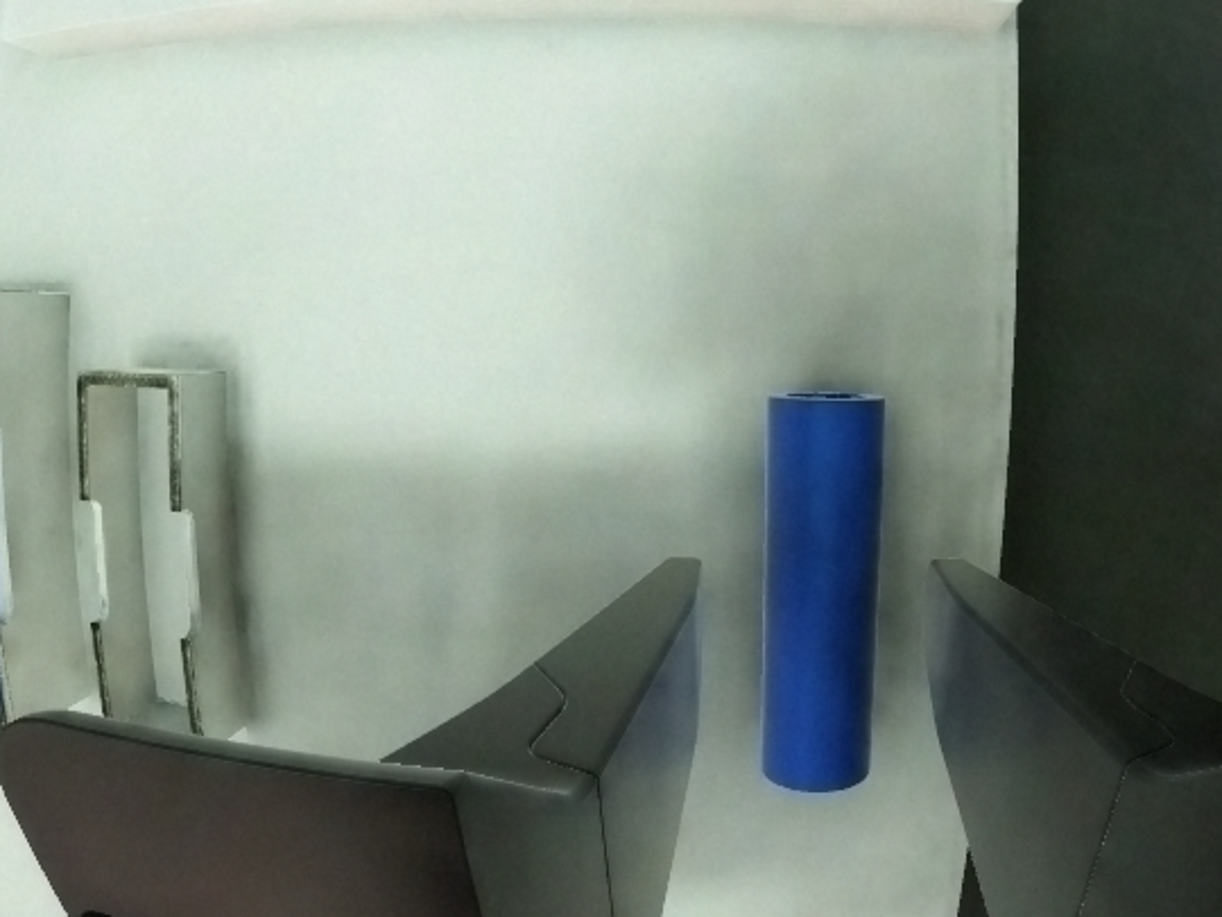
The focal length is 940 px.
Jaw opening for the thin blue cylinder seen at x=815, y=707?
1.4 cm.

